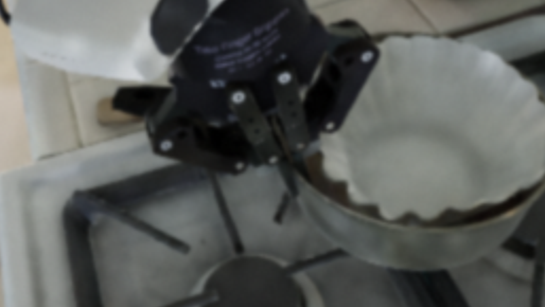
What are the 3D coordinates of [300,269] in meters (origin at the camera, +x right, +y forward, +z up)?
(0.018, 0.484, -0.077)

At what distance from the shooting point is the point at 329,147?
0.426m

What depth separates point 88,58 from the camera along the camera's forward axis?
0.771 ft

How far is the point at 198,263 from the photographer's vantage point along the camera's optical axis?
0.555 meters

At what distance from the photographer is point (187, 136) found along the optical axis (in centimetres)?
35.5

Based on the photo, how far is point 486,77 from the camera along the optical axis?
453 mm

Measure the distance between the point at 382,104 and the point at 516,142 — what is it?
0.090 m

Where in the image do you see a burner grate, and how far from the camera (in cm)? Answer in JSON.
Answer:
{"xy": [85, 269], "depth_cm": 50.9}

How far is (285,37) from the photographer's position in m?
0.308

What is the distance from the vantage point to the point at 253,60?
303 millimetres

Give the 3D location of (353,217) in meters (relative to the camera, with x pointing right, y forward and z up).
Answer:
(0.042, 0.379, -0.032)

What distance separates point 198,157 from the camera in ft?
1.210
